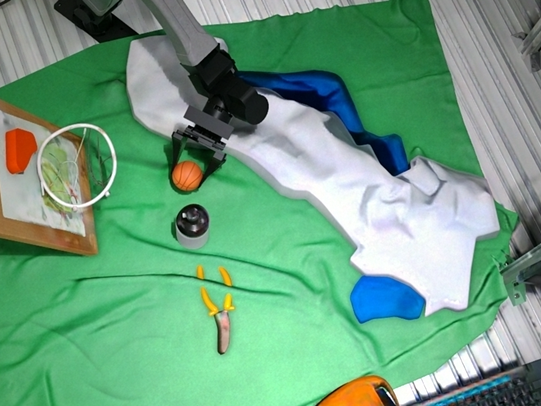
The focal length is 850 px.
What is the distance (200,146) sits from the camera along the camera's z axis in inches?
68.77

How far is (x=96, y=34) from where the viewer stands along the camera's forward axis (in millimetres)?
1807

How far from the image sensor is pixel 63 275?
1652 mm

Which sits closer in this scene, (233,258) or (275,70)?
(233,258)

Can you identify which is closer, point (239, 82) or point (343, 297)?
point (239, 82)

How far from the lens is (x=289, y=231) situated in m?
1.714

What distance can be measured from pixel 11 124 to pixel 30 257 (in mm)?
296

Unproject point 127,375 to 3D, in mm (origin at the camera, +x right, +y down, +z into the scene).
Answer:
(-272, 328, 1603)

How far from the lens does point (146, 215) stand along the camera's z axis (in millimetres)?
1696

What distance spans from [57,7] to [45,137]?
387 mm

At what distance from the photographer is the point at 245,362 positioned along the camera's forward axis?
1628mm

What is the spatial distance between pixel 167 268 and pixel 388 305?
443 mm

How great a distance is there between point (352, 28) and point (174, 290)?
0.701 metres

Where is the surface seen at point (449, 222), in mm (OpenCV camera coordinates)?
(359, 39, 1705)

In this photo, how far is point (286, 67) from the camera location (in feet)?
5.986

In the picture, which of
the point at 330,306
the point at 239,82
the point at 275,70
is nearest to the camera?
the point at 239,82

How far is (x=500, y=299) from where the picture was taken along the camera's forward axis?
170.0cm
